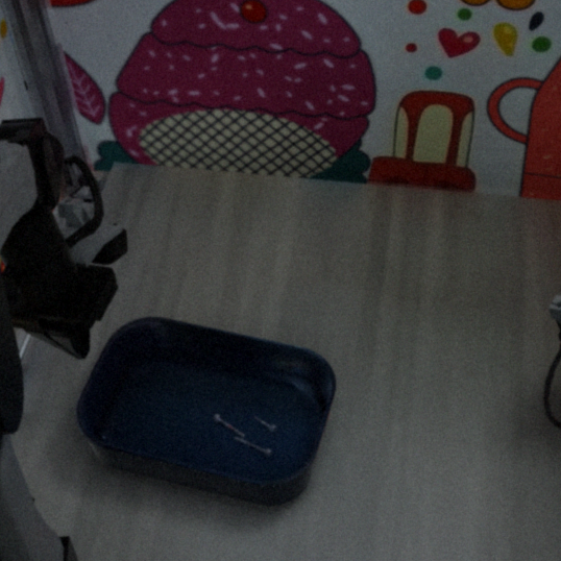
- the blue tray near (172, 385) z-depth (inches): 41.9
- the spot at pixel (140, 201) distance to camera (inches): 49.2
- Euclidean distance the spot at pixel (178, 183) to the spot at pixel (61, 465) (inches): 16.6
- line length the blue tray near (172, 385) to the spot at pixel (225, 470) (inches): 4.8
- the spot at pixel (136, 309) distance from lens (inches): 44.8
